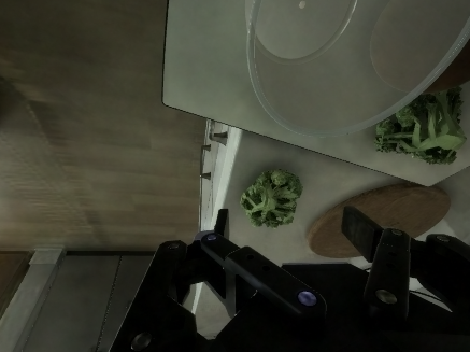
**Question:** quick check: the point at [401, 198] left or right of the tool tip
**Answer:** right

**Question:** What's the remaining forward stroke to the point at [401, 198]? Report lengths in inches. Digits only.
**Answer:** 3.1

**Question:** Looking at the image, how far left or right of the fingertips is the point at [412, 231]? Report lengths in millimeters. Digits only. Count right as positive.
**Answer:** 224

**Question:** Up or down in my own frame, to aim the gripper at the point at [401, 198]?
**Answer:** down

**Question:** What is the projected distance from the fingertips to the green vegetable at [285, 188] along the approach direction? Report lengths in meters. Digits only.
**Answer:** 0.026

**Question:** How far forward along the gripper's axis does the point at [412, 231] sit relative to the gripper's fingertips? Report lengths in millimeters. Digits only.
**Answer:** 128

